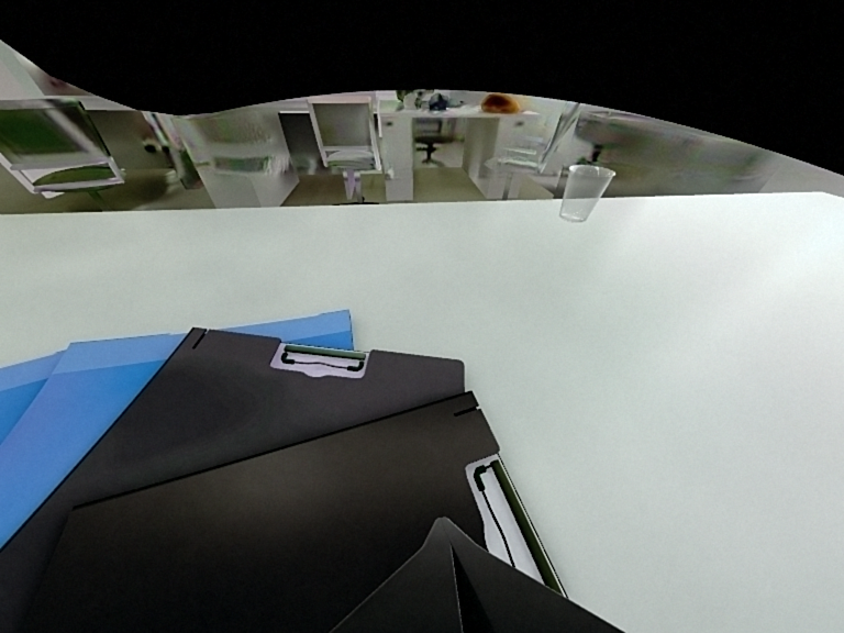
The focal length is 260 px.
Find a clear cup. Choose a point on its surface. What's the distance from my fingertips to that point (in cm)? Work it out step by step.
Where the fingertips would meet: pixel (442, 535), depth: about 9.5 cm
Clear cup: pixel (576, 192), depth: about 59.3 cm
Ahead = object depth - fingertip depth = 59.3 - 9.5 = 49.8 cm
Right of the fingertips: about 34.3 cm
Down from the fingertips: about -36.1 cm
Straight-line distance = sqrt(ahead^2 + right^2 + down^2) = sqrt(49.8^2 + 34.3^2 + (-36.1)^2) = 70.4 cm
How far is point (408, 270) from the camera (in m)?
0.474
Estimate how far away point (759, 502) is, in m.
0.223
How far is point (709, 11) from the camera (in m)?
0.023
